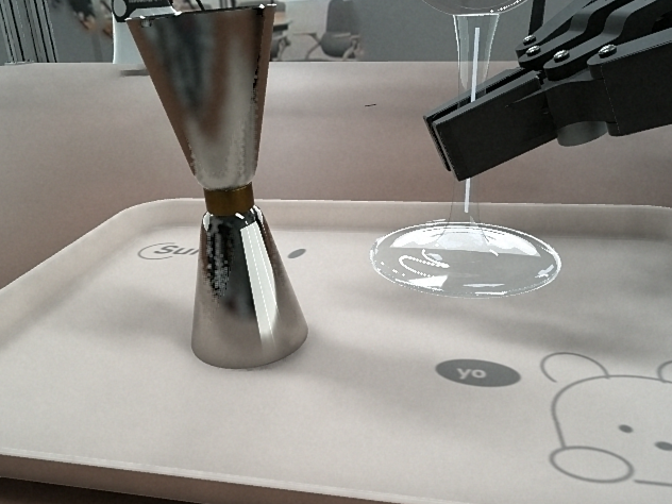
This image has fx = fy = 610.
What's nearer the camera in this picture, the clear wine glass at 498,259 or the metal jigger at 204,77? metal jigger
What's nearer the camera in this picture, point 136,27 or point 240,354? point 136,27
What's nearer the camera in this picture, point 501,430 or point 308,234? point 501,430
What's nearer the camera in this picture, point 89,265 or point 572,42? point 572,42
Straight-line distance, the metal jigger at 204,77 to the clear wine glass at 498,259 in mm? Number only. 121
Can you measure point 240,354 to point 501,430 in mm? Number only. 90
Is distance camera to point 326,424 smaller than 90mm? Yes or no? No
